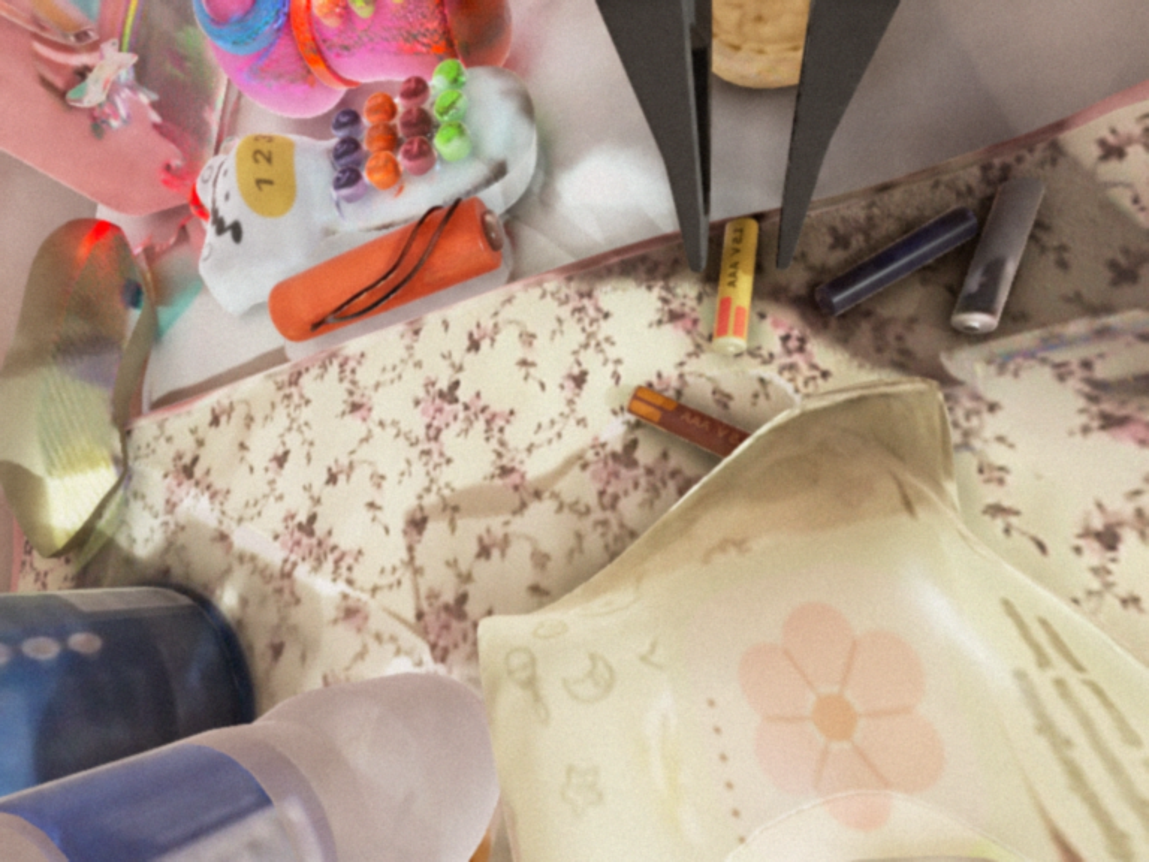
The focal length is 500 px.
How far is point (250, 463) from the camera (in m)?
0.211
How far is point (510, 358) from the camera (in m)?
0.185
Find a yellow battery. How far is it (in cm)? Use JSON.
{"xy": [736, 283], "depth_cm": 15.5}
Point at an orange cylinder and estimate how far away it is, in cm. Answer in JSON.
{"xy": [451, 250], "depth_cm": 19.5}
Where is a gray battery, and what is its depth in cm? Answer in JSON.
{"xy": [1004, 241], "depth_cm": 13.5}
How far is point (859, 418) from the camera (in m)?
0.109
